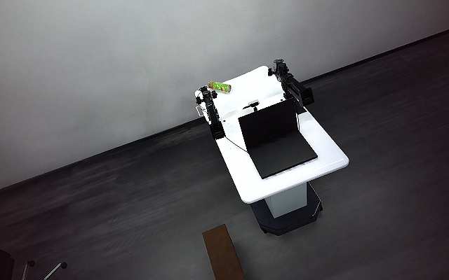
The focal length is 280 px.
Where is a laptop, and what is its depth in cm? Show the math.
Pixel: (268, 141)
Endpoints: (264, 107), (288, 169)
Size in the image = √((288 - 264)² + (169 - 107)²) = 66 px
Real size ≈ 41.0 cm
Depth = focal length · real size / size in the image = 280 · 41.0 / 66 = 173.9 cm
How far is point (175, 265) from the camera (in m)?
2.244
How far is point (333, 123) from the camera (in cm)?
288.3
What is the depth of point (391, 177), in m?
2.374
